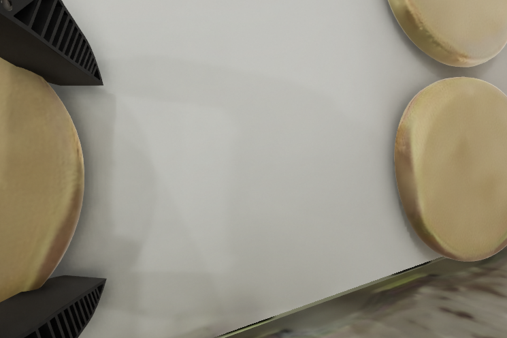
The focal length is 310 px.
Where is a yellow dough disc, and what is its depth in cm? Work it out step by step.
Pixel: (468, 189)
Endpoints: (452, 77), (475, 260)
Apparent span = √((475 - 452)² + (260 - 77)²) = 184 px
True span ≈ 14.4 cm
Distance from the camera = focal length · true span / apparent span = 310 · 14.4 / 184 = 24.3 cm
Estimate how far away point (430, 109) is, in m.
0.22
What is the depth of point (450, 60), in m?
0.24
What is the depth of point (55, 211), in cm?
13.9
